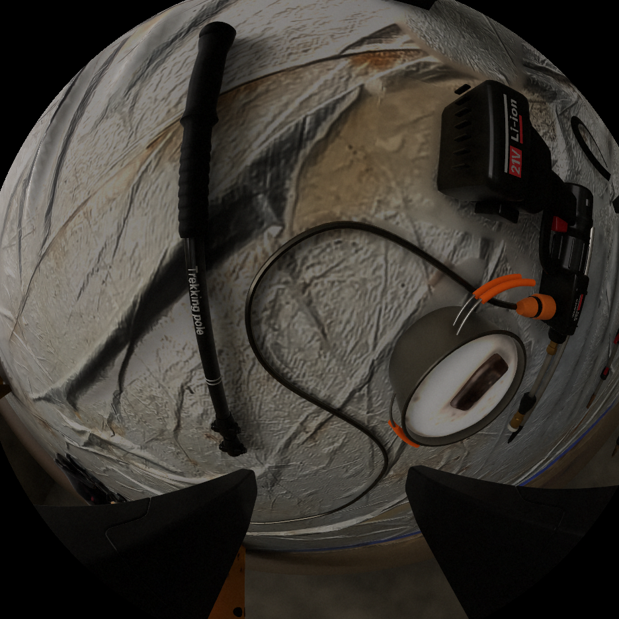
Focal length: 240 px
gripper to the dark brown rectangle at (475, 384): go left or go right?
right
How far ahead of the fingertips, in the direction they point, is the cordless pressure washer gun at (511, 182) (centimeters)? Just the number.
3.1
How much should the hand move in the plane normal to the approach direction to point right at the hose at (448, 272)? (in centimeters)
right: 10.2 and up: 8.7
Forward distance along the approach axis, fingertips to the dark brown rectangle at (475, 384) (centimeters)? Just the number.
9.7
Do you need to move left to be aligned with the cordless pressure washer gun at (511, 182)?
No
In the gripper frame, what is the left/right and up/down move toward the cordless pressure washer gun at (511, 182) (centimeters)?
right: 10.8 and up: 12.9
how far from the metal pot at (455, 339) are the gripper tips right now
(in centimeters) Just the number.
13.0
